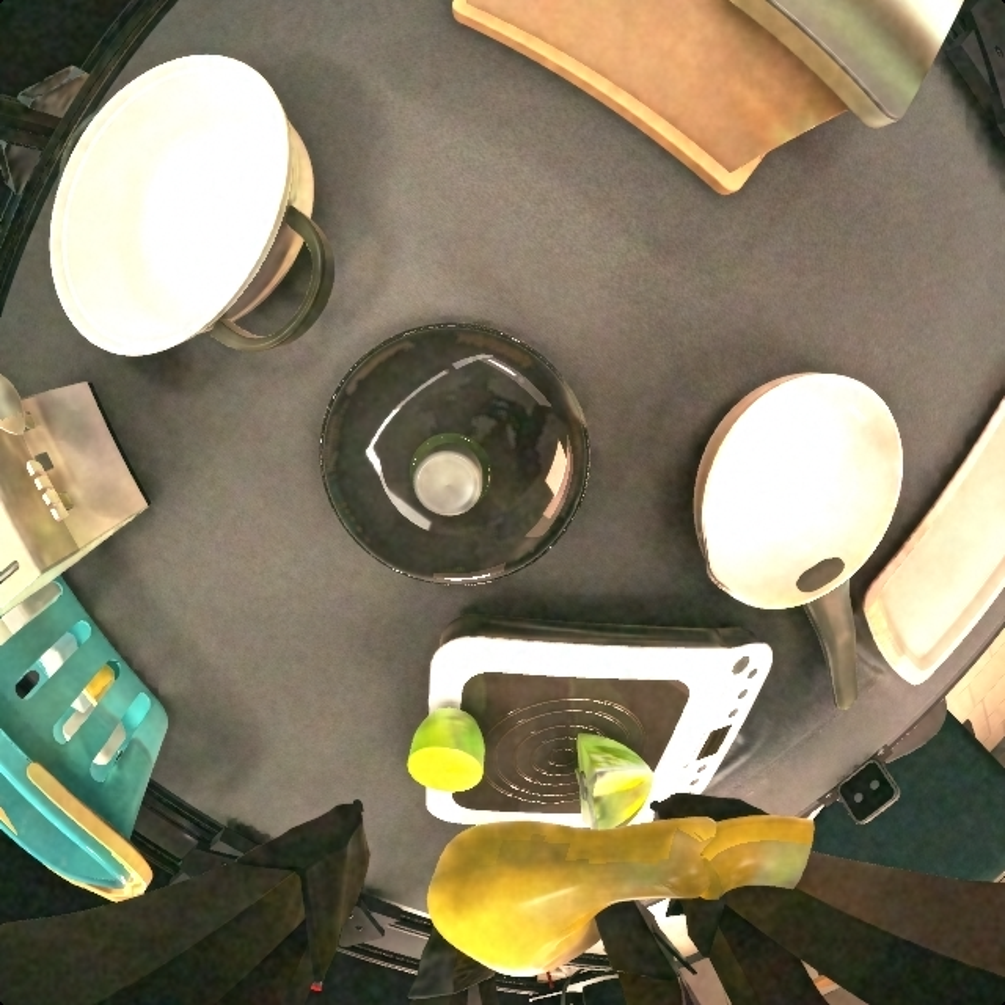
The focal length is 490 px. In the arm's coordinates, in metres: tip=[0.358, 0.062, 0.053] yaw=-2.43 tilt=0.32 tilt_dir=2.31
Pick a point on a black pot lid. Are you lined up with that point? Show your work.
Black pot lid: at (468, 470)
Going straight down, the gripper lands at: (501, 537)
Gap right in the picture ~ -0.012 m
Gap up in the picture ~ 0.033 m
Picture right, in the arm's axes = (cos(yaw), sin(yaw)) = (cos(-2.43), sin(-2.43)) = (-0.757, -0.653)
Picture up, in the arm's axes = (-sin(yaw), cos(yaw)) = (0.653, -0.757)
Move = gap right * picture right + gap up * picture up = -0.012 * (-0.757, -0.653) + 0.033 * (0.653, -0.757) = (0.031, -0.017) m
New position = tip + move = (0.358, 0.062) + (0.031, -0.017) = (0.389, 0.045) m
Distance to move = sqrt(0.031**2 + (-0.017)**2) = 0.035 m
Lined up (within 0.02 m)? 0.035 >= 0.02, so no
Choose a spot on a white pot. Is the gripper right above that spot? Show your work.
White pot: at (179, 233)
Going straight down, the gripper lands at: (501, 537)
Gap right in the picture ~ -0.147 m
Gap up in the picture ~ 0.141 m
Picture right, in the arm's axes = (cos(yaw), sin(yaw)) = (cos(-2.43), sin(-2.43)) = (-0.757, -0.653)
Picture up, in the arm's axes = (-sin(yaw), cos(yaw)) = (0.653, -0.757)
Move = gap right * picture right + gap up * picture up = -0.147 * (-0.757, -0.653) + 0.141 * (0.653, -0.757) = (0.203, -0.011) m
New position = tip + move = (0.358, 0.062) + (0.203, -0.011) = (0.561, 0.051) m
Distance to move = sqrt(0.203**2 + (-0.011)**2) = 0.203 m
Lined up (within 0.02 m)? 0.203 >= 0.02, so no
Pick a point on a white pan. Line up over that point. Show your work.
White pan: at (768, 501)
Going straight down, the gripper lands at: (501, 537)
Gap right in the picture ~ 0.130 m
Gap up in the picture ~ 0.010 m
Picture right, in the arm's axes = (cos(yaw), sin(yaw)) = (cos(-2.43), sin(-2.43)) = (-0.757, -0.653)
Picture up, in the arm's axes = (-sin(yaw), cos(yaw)) = (0.653, -0.757)
Move = gap right * picture right + gap up * picture up = 0.130 * (-0.757, -0.653) + 0.010 * (0.653, -0.757) = (-0.092, -0.092) m
New position = tip + move = (0.358, 0.062) + (-0.092, -0.092) = (0.266, -0.030) m
Distance to move = sqrt((-0.092)**2 + (-0.092)**2) = 0.130 m
Lined up before moving (within 0.02 m)? 0.130 >= 0.02, so no
